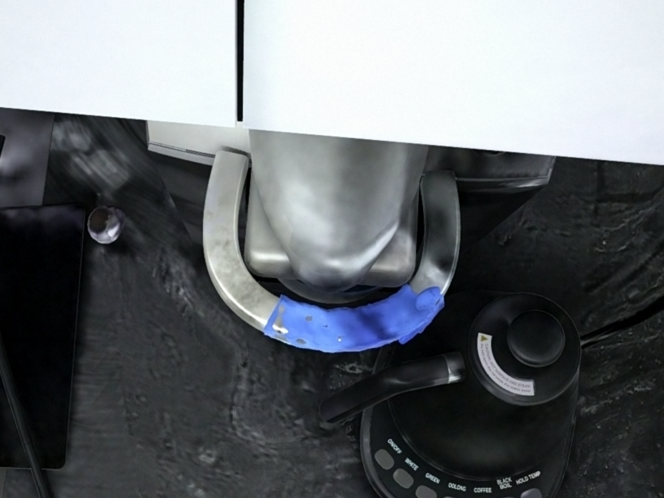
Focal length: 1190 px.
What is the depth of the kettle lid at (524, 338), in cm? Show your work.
Real size ~ 7.4 cm
Opposite edges: (524, 292), (524, 405)
Size in the image = 405 - 292 = 113 px
Distance = focal length * real size / size in the image = 1190 * 7.4 / 113 = 77.9 cm
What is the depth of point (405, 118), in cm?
50.8
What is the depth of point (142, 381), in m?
0.959
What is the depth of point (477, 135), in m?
0.521
